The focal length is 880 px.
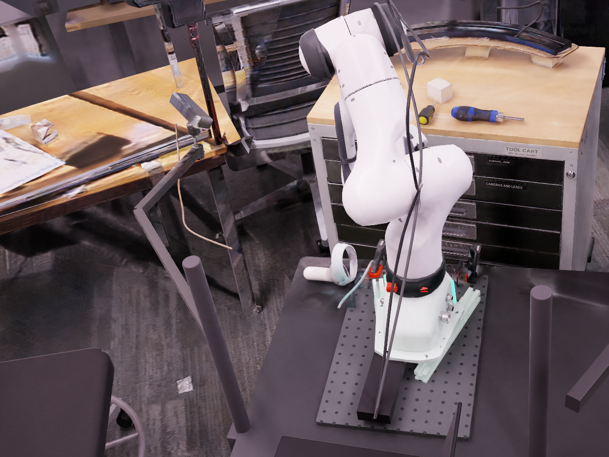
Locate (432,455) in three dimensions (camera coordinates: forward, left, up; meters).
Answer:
(1.662, -0.240, -0.427)

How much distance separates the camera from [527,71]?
93.82 inches

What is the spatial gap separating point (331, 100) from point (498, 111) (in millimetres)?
454

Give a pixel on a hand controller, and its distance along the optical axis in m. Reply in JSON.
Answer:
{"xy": [338, 268], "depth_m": 1.997}

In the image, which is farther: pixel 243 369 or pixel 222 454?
pixel 243 369

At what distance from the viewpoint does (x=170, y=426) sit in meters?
2.760

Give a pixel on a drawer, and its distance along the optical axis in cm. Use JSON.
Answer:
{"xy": [529, 197], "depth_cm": 226.6}

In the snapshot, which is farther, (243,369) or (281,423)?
(243,369)

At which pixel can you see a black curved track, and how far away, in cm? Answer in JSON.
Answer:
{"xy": [444, 33], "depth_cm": 246.8}

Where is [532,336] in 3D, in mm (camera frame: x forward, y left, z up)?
(1369, -353, -168)

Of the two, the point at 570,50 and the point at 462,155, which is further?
the point at 570,50

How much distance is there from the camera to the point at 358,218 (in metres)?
1.634

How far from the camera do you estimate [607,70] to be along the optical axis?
3794 mm

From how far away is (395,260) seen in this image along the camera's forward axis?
5.731 ft

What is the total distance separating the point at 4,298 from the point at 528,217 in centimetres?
203.9

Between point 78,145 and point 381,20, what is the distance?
52.29 inches

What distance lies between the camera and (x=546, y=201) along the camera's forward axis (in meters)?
2.254

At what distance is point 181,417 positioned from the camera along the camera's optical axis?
2.779m

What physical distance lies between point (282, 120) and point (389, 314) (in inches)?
53.44

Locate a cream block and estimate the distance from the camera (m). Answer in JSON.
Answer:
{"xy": [435, 90], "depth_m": 2.314}

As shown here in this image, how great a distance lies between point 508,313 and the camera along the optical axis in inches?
75.22
